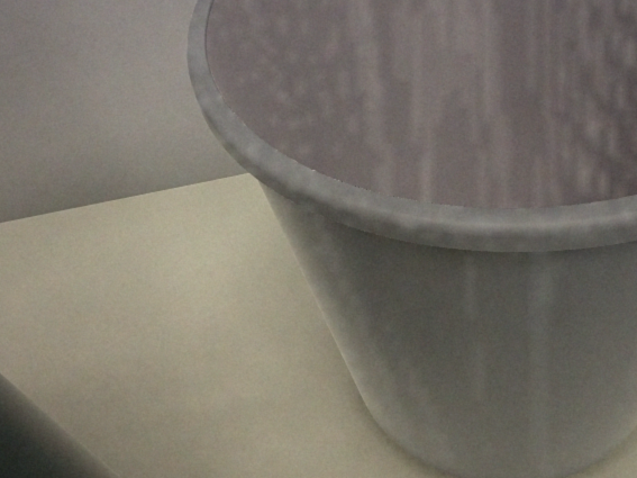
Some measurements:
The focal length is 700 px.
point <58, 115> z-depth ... 613mm
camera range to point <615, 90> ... 400mm
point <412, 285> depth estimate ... 241mm
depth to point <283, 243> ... 562mm
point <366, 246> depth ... 234mm
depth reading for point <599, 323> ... 246mm
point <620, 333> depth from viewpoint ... 257mm
